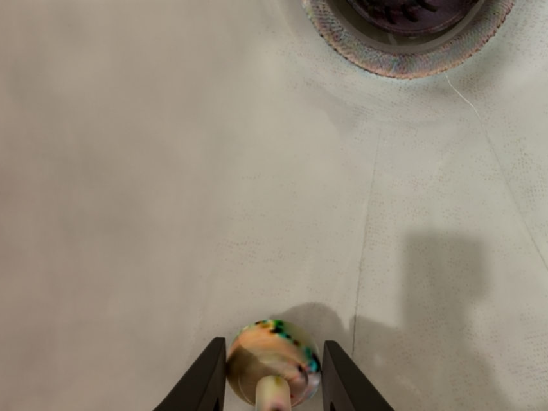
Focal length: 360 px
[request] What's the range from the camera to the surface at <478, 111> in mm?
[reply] Approx. 165 millimeters
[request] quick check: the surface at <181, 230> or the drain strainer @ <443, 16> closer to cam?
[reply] The surface at <181, 230>
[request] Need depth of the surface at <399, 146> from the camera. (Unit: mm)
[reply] Approx. 159 millimeters
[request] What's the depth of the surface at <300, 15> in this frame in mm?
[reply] Approx. 156 millimeters
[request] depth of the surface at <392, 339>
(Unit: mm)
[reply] Approx. 146 millimeters
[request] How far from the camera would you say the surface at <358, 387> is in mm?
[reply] Approx. 75 millimeters
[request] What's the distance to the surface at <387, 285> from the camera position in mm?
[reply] Approx. 153 millimeters
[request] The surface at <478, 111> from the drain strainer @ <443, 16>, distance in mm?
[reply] Approx. 49 millimeters
